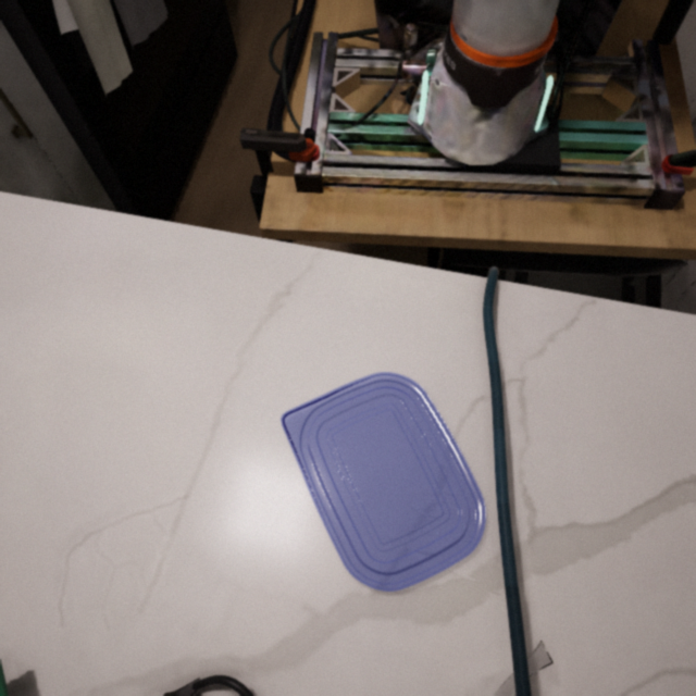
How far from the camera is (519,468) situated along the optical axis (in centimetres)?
47.0

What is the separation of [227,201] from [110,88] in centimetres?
54.7

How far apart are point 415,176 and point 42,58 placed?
83.2cm

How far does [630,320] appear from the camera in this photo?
1.711 feet

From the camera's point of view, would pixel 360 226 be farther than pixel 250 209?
No

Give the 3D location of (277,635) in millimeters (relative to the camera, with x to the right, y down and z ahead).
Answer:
(-50, 206, 425)

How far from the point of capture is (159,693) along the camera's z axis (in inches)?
16.23

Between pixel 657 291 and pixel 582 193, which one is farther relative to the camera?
pixel 657 291

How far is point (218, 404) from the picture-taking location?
50.2 centimetres

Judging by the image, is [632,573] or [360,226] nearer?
[632,573]

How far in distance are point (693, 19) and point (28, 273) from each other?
5.890ft

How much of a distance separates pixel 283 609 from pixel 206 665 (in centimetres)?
6.4

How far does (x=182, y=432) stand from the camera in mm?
493

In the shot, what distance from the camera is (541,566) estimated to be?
438 mm

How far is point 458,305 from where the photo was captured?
534 mm

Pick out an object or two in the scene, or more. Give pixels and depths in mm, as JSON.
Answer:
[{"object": "dark teal cable", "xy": [487, 321], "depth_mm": 489}, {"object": "blue plastic lid", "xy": [365, 471], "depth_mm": 465}, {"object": "black plug cord", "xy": [211, 681], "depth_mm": 398}]

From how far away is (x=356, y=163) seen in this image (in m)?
0.810

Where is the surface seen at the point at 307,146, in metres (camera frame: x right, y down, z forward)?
(-0.055, -0.272, 0.800)
